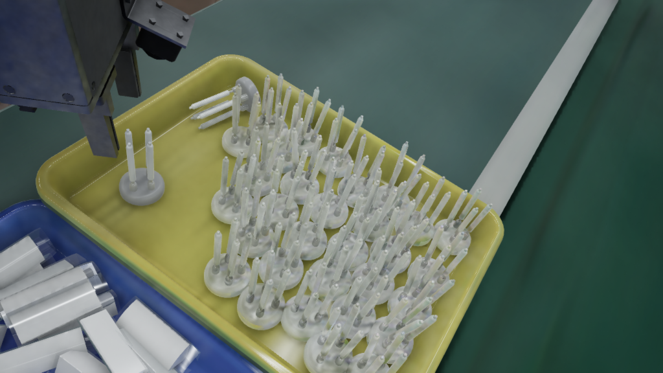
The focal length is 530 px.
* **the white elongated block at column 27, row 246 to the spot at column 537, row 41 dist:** 745 millimeters.
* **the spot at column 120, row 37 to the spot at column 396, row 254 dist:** 266 millimeters.
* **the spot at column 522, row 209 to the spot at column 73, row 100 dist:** 606 millimeters.
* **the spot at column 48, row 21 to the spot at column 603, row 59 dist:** 1067 millimeters.
